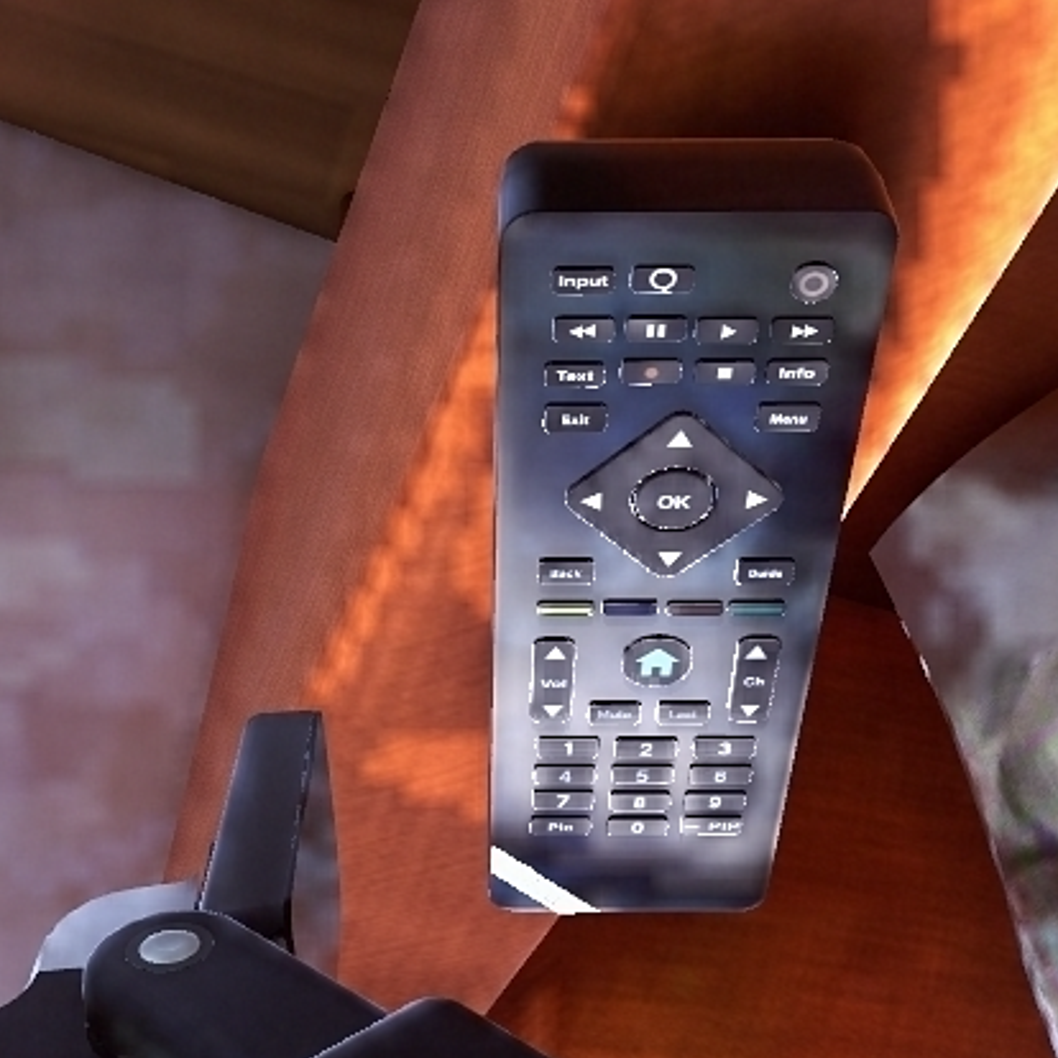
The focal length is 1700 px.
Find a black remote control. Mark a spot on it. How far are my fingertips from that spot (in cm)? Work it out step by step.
Where the fingertips would meet: pixel (753, 716), depth ≈ 17.2 cm
Black remote control: pixel (750, 320), depth ≈ 24.0 cm
Ahead = object depth - fingertip depth = 24.0 - 17.2 = 6.8 cm
Right of the fingertips ≈ 1.3 cm
Down from the fingertips ≈ -4.8 cm
Total distance = sqrt(ahead^2 + right^2 + down^2) = sqrt(6.8^2 + 1.3^2 + (-4.8)^2) = 8.4 cm
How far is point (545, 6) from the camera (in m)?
0.316
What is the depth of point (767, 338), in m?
0.243
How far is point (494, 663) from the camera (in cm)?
29.0
